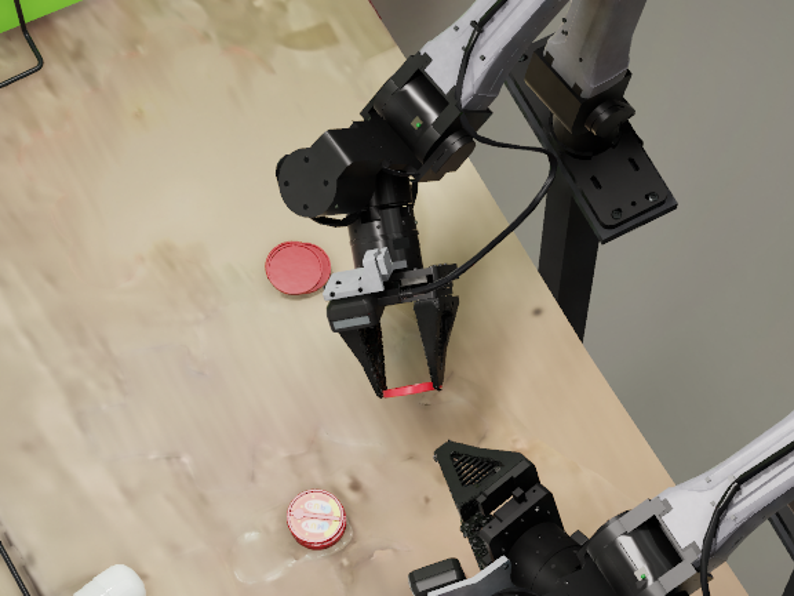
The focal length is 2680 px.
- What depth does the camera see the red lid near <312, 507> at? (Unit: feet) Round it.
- ~8 ft
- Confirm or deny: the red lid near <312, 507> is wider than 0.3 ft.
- nope
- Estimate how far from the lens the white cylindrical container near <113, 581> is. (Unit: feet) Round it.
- ~7 ft
